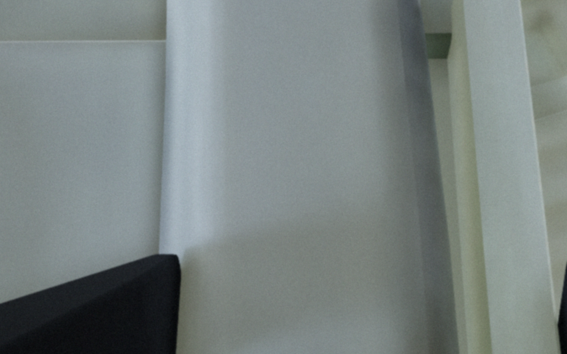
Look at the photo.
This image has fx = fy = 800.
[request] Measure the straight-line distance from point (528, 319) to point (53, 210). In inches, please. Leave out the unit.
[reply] 2.3
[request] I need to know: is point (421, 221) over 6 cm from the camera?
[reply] yes
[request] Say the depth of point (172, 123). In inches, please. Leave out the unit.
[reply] 4.0
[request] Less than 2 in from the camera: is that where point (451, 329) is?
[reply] no
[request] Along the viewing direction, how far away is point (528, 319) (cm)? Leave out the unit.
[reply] 8.5
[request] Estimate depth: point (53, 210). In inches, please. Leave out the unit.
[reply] 4.0
